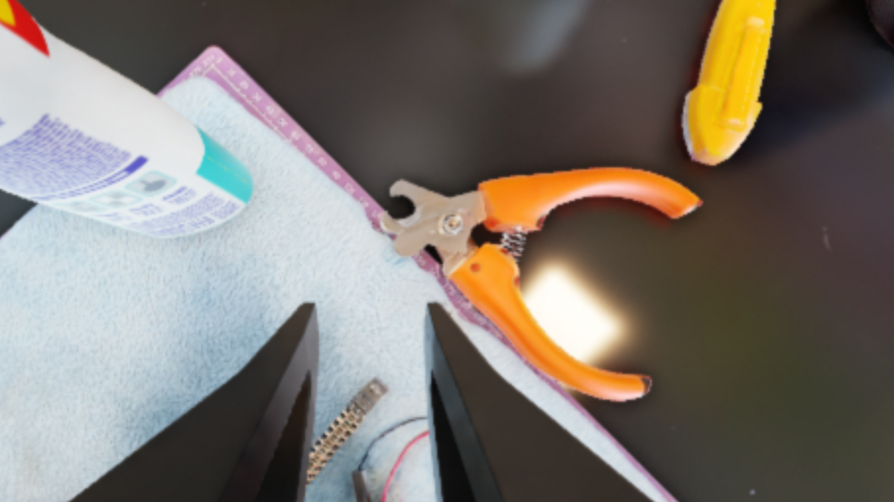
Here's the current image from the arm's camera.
I need the approach-axis distance from the fingertips to the orange-handled clippers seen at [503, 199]. Report lengths in mm. Answer in JSON.
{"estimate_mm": 122}
How far should you strafe to line up with the orange-handled clippers in mm? Answer in JSON. Count right as positive.
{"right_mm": 60}
